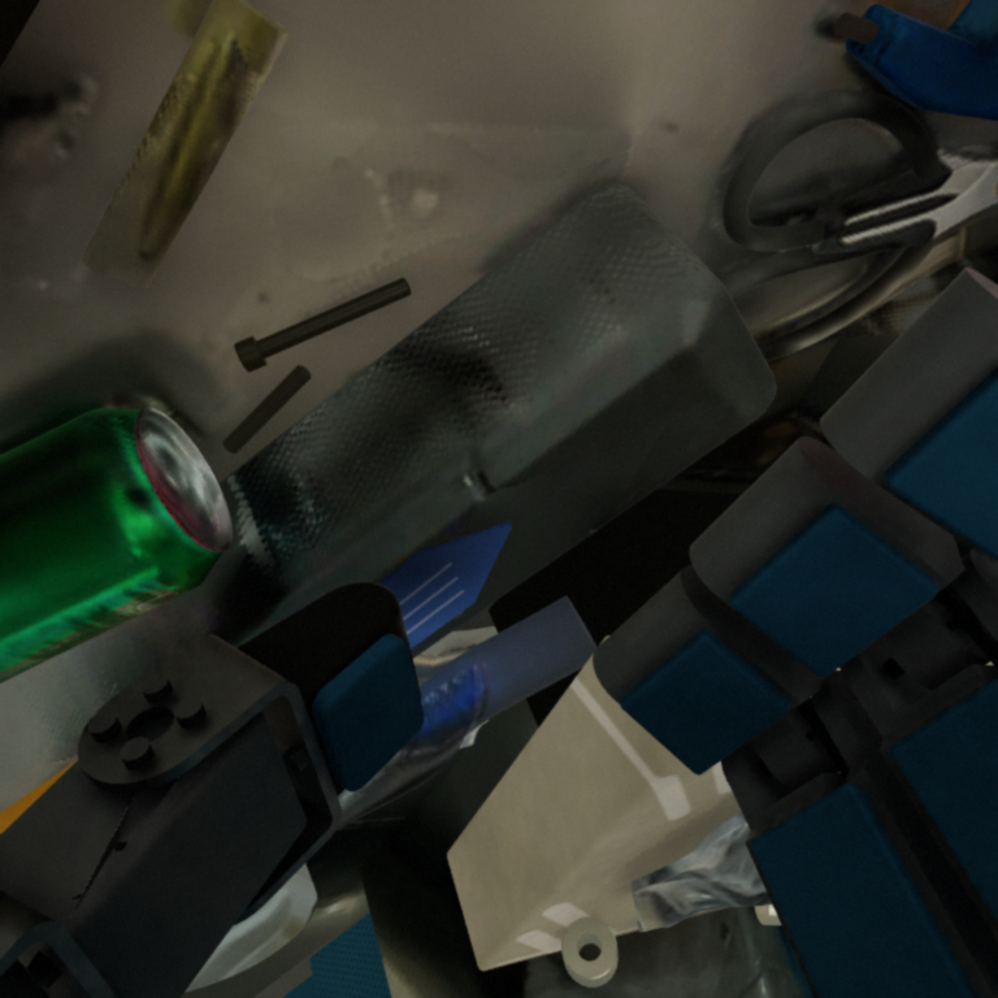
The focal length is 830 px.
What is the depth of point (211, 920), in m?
0.115
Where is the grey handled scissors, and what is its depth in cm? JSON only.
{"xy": [933, 190], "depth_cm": 30.6}
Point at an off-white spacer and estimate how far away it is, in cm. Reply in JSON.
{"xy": [584, 931], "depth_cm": 26.9}
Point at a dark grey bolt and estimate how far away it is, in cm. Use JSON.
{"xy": [396, 290], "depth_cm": 26.5}
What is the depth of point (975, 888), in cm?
10.7
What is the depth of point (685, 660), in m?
0.134
